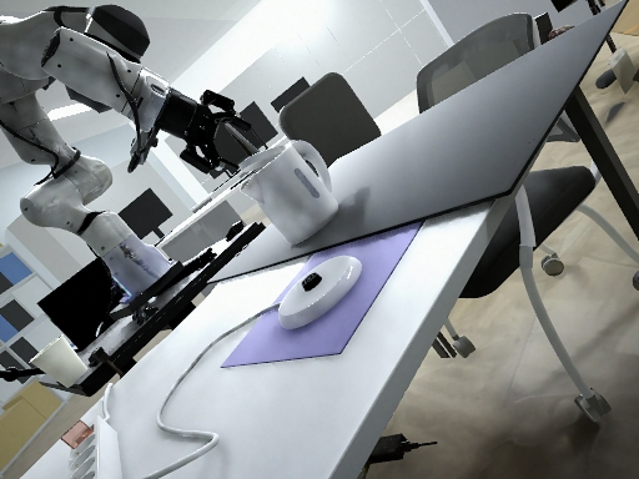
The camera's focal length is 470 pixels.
[request] From the camera, how far is the spot at (234, 396)? Roughly is fine.
[reply] About 56 cm.
[request] Is it the case that the black board at (519, 109) lies farther from the camera than the white kettle at (297, 187)?
[reply] Nope.
[request] does the white paper cup at (56, 361) sit closer to the lens than the kettle power cord at (160, 473) does
[reply] Nope.
[request] Estimate depth: the purple mat at (371, 250). Roughly is fine.
[reply] About 65 cm.
[request] I need to know if the spot at (159, 374) is closer than 30 cm to the camera.
[reply] Nope.
